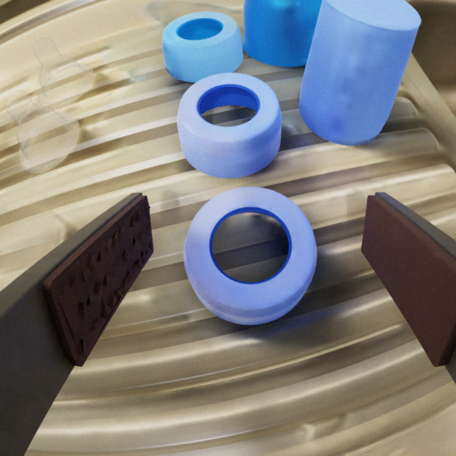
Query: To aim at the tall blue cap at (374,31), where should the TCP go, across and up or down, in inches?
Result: 1.4 in to the right, 2.5 in up.
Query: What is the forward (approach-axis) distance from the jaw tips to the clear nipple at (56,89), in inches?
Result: Approximately 2.7 in.
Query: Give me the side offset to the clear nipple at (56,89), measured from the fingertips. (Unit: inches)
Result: 4.4 in to the left.
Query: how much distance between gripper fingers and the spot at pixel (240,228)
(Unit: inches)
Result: Approximately 0.9 in.
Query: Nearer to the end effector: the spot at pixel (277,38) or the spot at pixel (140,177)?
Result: The spot at pixel (140,177).
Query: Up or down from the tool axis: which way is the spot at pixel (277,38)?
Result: Up.
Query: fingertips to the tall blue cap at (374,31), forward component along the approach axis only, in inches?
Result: Approximately 0.3 in.
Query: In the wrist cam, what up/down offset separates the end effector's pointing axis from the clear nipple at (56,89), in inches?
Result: 2.1 in up.
